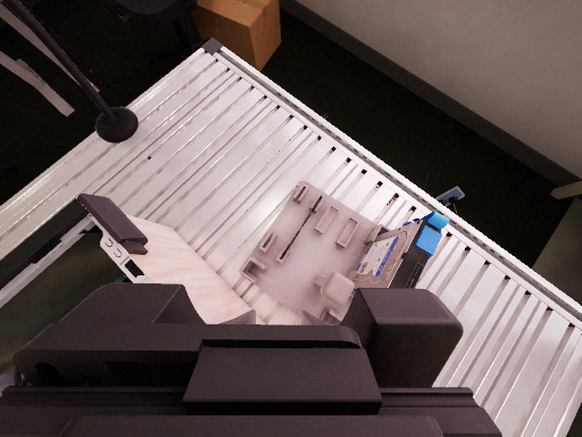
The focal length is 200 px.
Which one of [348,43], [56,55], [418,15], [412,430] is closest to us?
[412,430]

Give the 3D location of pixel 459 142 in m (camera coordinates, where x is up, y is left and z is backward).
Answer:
(0.496, -1.108, -1.309)

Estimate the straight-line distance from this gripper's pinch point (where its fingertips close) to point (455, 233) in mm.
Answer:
396

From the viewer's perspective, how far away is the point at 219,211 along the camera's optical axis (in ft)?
1.297

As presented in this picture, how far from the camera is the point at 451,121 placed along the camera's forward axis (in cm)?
134.5

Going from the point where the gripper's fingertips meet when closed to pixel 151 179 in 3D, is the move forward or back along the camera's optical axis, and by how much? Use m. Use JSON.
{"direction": "forward", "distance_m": 0.269}

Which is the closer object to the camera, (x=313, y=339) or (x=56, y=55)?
(x=313, y=339)

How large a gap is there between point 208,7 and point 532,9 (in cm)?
160.4

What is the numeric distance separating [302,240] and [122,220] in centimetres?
26.2

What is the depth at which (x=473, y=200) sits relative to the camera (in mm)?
1223

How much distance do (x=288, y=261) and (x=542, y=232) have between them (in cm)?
169.3

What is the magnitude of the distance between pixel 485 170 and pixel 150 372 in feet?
5.881

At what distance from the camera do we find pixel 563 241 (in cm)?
116.0

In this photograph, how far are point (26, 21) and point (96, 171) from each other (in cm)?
22.9

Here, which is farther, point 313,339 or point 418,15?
point 418,15

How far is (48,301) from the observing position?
0.879 feet

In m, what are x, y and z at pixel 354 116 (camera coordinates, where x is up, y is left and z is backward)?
(0.697, -0.432, -1.366)

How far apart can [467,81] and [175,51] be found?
73.75 inches

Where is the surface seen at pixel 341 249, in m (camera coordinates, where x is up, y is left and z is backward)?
(-0.058, -0.094, -0.369)

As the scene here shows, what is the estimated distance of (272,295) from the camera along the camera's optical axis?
1.151ft

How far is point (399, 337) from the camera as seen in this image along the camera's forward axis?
1.67 inches

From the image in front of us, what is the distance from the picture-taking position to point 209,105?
1.510 ft

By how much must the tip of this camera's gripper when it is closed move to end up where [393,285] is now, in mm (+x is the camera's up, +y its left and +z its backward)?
(3, -117, -58)

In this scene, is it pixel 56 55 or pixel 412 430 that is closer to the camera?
pixel 412 430

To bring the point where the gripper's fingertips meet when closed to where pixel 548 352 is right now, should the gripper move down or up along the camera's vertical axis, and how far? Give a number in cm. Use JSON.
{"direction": "down", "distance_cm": 15.0}

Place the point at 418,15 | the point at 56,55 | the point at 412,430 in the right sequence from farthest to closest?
the point at 418,15 → the point at 56,55 → the point at 412,430

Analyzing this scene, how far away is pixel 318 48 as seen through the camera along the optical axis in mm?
1499
